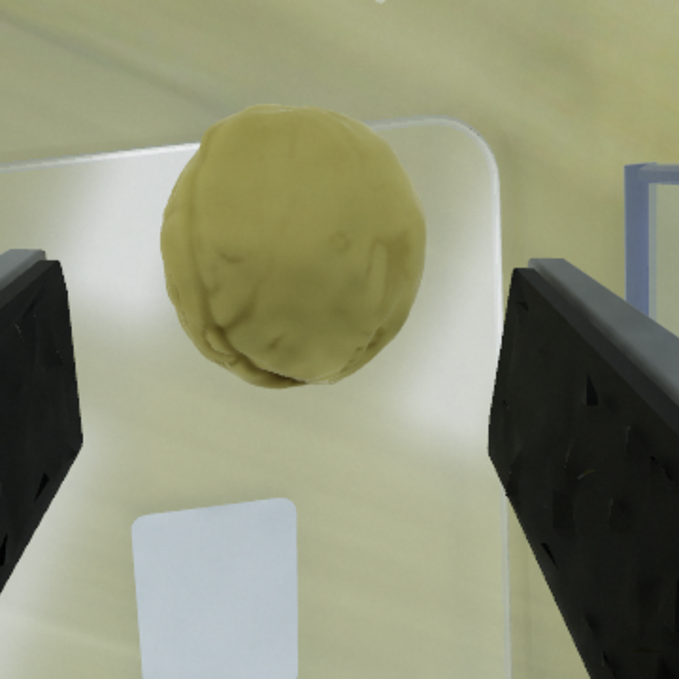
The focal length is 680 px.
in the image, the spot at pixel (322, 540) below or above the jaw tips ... below
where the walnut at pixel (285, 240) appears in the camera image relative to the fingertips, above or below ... above
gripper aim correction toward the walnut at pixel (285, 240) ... left by 0.0 cm, up by 1.3 cm
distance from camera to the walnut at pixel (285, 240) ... 8.1 cm
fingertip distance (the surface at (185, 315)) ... 1.9 cm
